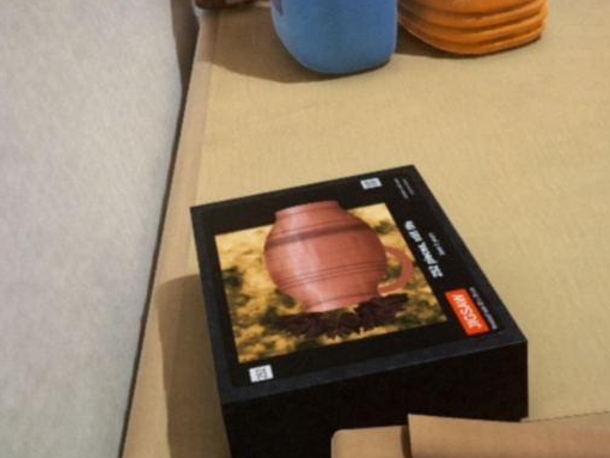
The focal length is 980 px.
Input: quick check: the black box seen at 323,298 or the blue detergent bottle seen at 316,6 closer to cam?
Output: Closer: the black box
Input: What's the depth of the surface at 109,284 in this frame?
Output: Maybe 56.4 centimetres.
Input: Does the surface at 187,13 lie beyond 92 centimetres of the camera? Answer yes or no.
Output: yes
